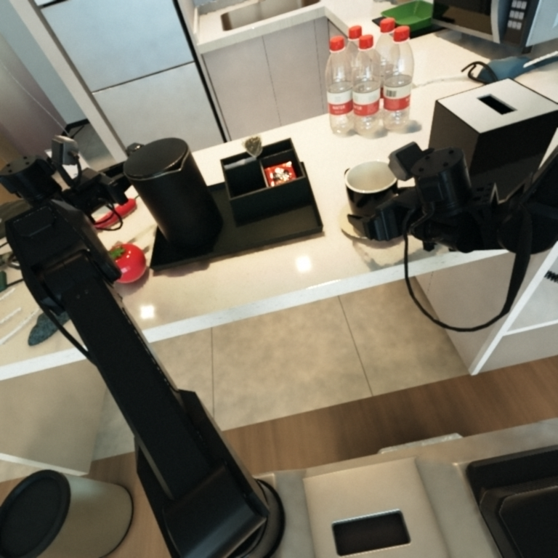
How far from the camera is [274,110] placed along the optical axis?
6.391 ft

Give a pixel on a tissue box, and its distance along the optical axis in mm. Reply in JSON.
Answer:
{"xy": [469, 111], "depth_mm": 516}

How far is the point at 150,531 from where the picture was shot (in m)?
1.064

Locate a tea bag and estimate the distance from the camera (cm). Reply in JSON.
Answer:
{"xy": [255, 150], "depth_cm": 66.1}

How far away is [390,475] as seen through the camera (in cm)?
43.5

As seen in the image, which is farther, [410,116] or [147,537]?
[147,537]

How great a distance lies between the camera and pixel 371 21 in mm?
1304

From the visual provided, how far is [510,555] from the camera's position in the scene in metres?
0.295

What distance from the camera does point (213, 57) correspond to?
5.574ft

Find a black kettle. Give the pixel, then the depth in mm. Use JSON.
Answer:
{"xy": [175, 208], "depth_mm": 592}

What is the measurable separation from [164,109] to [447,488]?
2.058 m

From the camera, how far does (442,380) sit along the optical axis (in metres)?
1.162

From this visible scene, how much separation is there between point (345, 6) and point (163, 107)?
104.9 centimetres

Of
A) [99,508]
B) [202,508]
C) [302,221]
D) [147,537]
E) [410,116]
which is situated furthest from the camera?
[147,537]

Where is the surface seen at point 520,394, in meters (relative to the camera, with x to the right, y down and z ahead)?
(0.807, 0.385, 1.084)

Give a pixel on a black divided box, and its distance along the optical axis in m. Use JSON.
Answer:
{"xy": [251, 203], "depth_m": 0.672}

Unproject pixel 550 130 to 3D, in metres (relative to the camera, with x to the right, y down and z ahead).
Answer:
(0.413, -0.226, 0.494)

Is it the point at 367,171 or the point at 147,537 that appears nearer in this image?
the point at 367,171

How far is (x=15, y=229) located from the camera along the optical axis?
38.1 cm

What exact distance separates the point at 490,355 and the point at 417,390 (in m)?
0.289

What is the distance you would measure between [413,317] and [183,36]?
67.28 inches

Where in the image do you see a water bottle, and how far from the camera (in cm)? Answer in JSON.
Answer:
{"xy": [402, 78], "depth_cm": 70.1}
